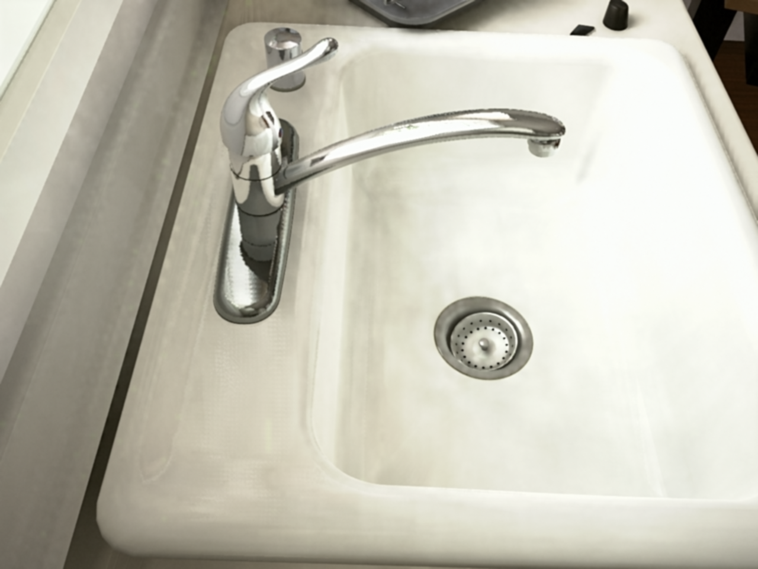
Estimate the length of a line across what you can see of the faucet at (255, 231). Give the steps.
Real size ≈ 14.0 cm
Edge pixels: (246, 324), (263, 155)
Size in pixels = √((263 - 246)² + (324 - 155)²) = 170 px
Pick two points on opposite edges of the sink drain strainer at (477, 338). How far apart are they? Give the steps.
Real size ≈ 7.8 cm
Edge pixels: (453, 331), (515, 351)
Size in pixels = √((515 - 453)² + (351 - 331)²) = 65 px
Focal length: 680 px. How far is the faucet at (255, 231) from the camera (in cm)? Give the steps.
Depth = focal length · real size / size in pixels = 680 · 14.0 / 170 = 56.0 cm
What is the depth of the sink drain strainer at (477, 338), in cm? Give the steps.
Depth = focal length · real size / size in pixels = 680 · 7.8 / 65 = 81.6 cm
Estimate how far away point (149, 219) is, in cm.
63.1
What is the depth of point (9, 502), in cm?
41.2
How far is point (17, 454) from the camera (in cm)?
41.9
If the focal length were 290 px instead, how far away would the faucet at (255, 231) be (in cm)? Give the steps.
Depth = focal length · real size / size in pixels = 290 · 14.0 / 170 = 23.9 cm
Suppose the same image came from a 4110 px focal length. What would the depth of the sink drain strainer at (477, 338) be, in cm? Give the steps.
Depth = focal length · real size / size in pixels = 4110 · 7.8 / 65 = 493.2 cm
